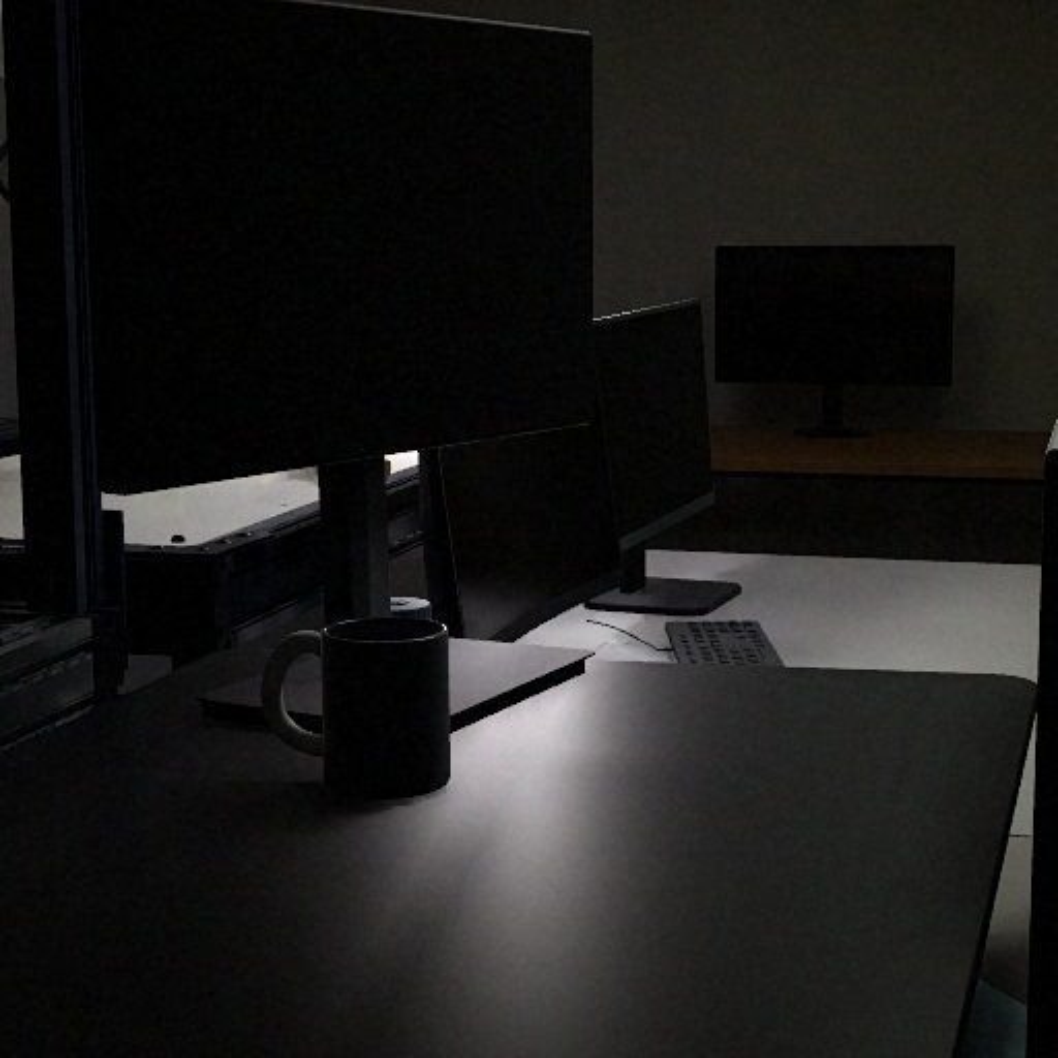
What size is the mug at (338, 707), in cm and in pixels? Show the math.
True size ≈ 12.7 cm
Opposite edges: (262, 707), (449, 707)
Size in the image = 449 - 262 = 187 px
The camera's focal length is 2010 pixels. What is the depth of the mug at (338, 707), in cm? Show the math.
Distance = focal length · true size / size in the image = 2010 · 12.7 / 187 = 136.5 cm
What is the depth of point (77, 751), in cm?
139.0
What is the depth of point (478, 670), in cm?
156.0
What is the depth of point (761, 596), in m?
2.94
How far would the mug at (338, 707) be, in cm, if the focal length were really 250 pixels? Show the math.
Distance = focal length · true size / size in the image = 250 · 12.7 / 187 = 17.0 cm
